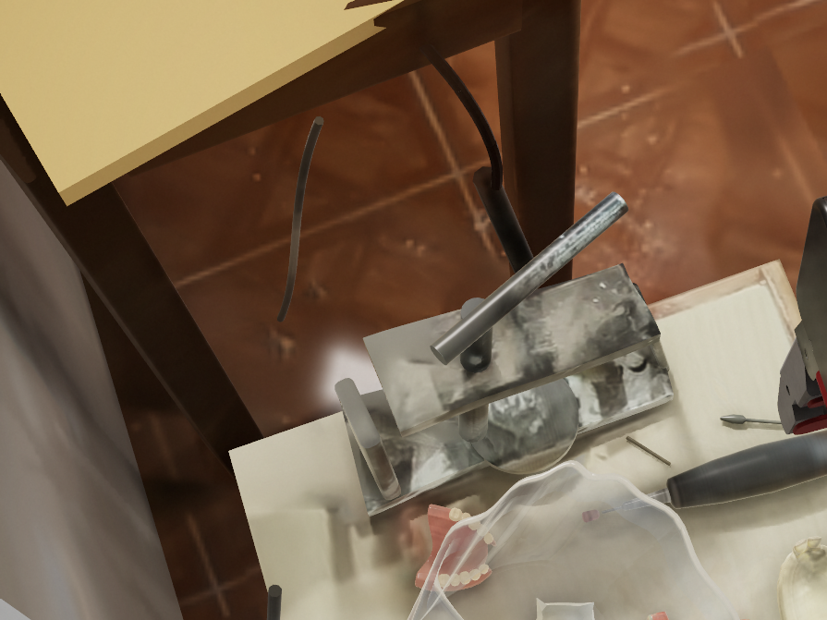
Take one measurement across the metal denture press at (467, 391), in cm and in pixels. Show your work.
Real span ≈ 20.1 cm
Opposite edges: (352, 455), (642, 295)
Span in the image = sqrt((642 - 352)^2 + (455 - 295)^2) = 331 px
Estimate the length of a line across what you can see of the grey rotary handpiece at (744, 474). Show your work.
Real span ≈ 2.9 cm
Opposite edges: (737, 451), (751, 497)
Span in the image = sqrt((751 - 737)^2 + (497 - 451)^2) = 48 px
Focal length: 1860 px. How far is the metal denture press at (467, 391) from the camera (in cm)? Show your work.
Distance from the camera = focal length * real span / span in the image = 1860 * 20.1 / 331 = 112.9 cm
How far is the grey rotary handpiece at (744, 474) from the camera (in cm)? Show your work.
Distance from the camera = focal length * real span / span in the image = 1860 * 2.9 / 48 = 112.4 cm
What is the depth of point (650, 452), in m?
1.17
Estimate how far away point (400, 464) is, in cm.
115.6
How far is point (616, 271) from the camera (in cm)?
106.8
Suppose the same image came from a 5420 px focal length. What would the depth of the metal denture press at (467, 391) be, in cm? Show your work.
Distance from the camera = focal length * real span / span in the image = 5420 * 20.1 / 331 = 329.1 cm
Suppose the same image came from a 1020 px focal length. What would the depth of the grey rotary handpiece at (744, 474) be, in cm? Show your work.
Distance from the camera = focal length * real span / span in the image = 1020 * 2.9 / 48 = 61.6 cm
